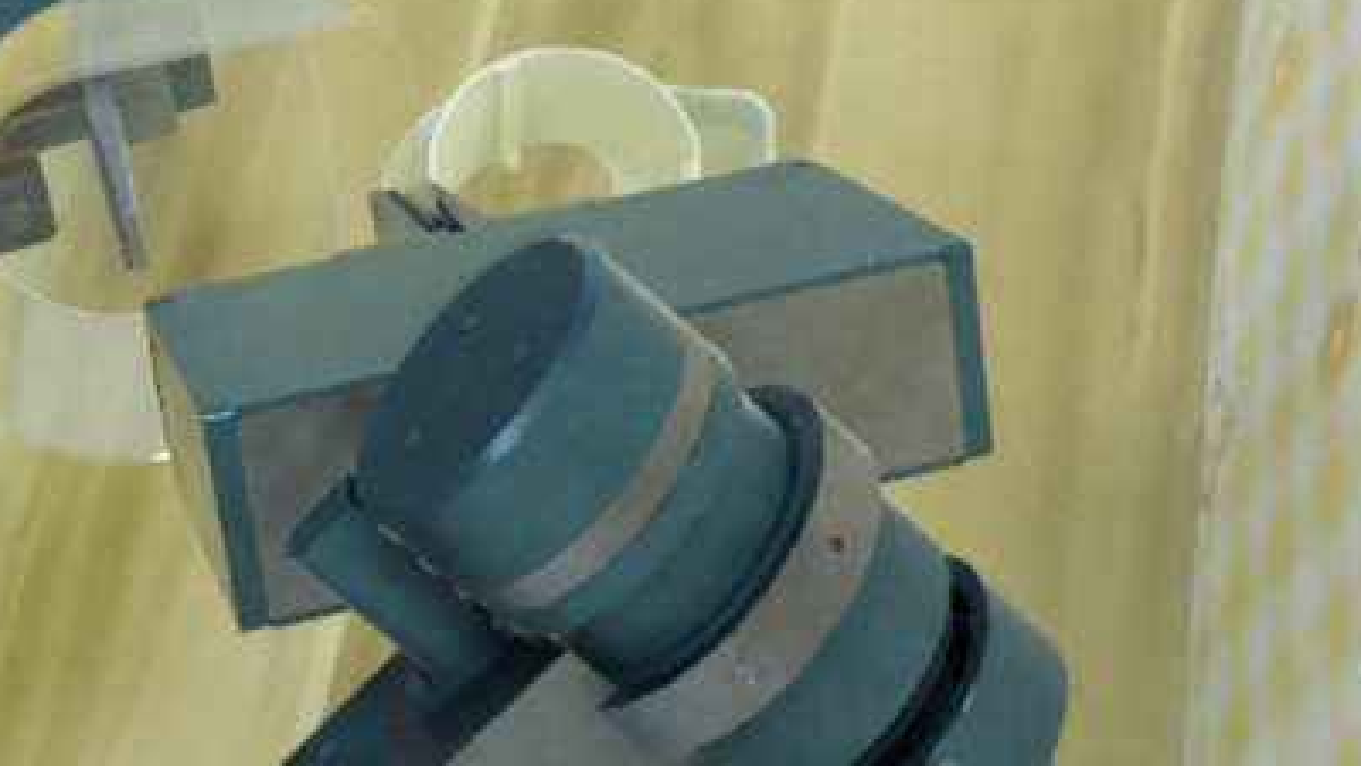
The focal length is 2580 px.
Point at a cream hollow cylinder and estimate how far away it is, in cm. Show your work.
Location: (539, 90)
Endpoints: (435, 122), (686, 114)
Apparent size = sqrt((686 - 435)^2 + (122 - 114)^2) = 251 px
Real size: about 7.7 cm
Distance = focal length * real size / apparent size = 2580 * 7.7 / 251 = 79.1 cm
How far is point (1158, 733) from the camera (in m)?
0.918
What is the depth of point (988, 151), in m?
1.035
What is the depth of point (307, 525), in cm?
34.4
